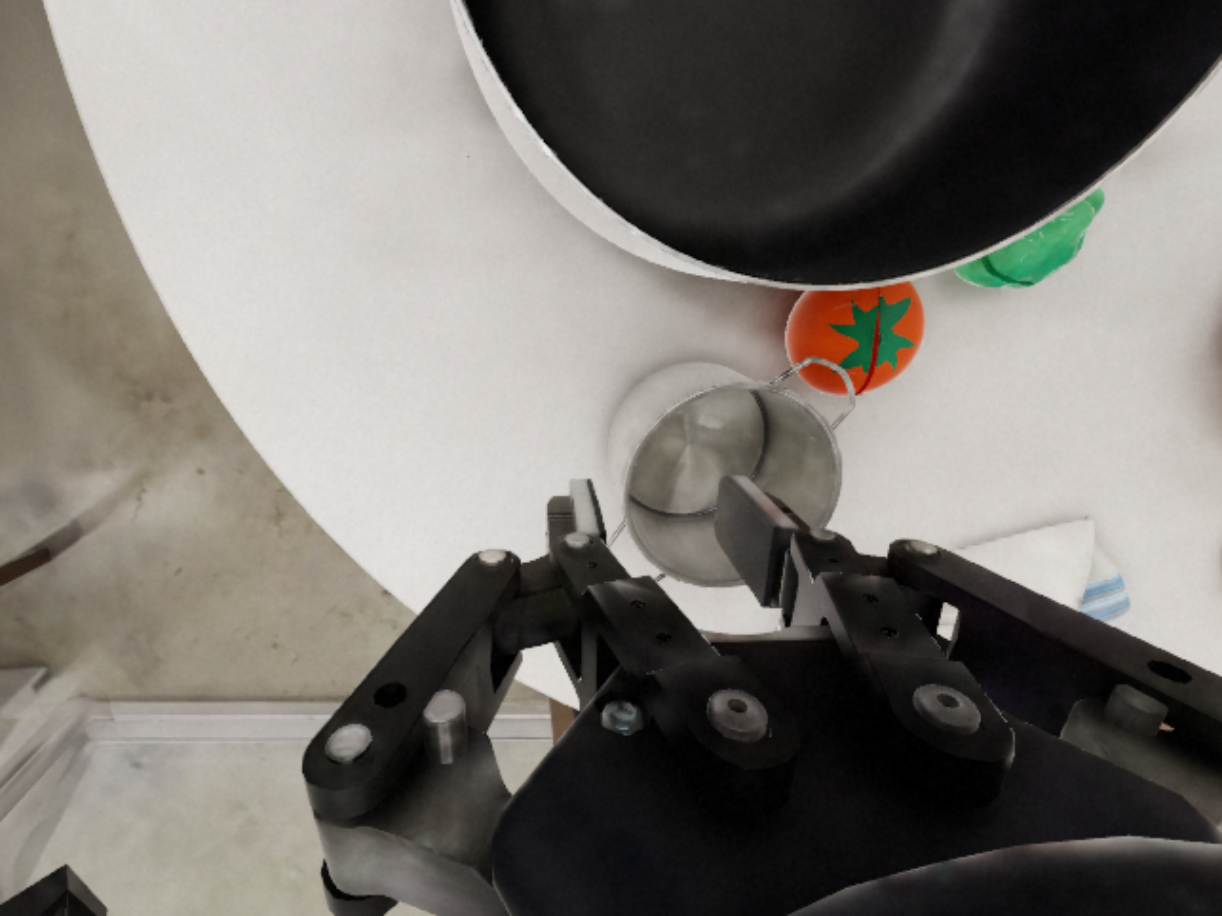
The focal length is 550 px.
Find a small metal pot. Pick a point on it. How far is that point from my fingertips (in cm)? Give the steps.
Where the fingertips would meet: at (654, 506), depth ≈ 16.8 cm
Small metal pot: at (709, 441), depth ≈ 30.0 cm
Forward = object depth - fingertip depth = 30.0 - 16.8 = 13.2 cm
Right of the fingertips ≈ 5.5 cm
Down from the fingertips ≈ -2.1 cm
Total distance = √(forward² + right² + down²) = √(13.2² + 5.5² + (-2.1)²) = 14.5 cm
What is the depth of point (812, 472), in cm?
25.8
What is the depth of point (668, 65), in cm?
24.1
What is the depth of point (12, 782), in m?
1.050
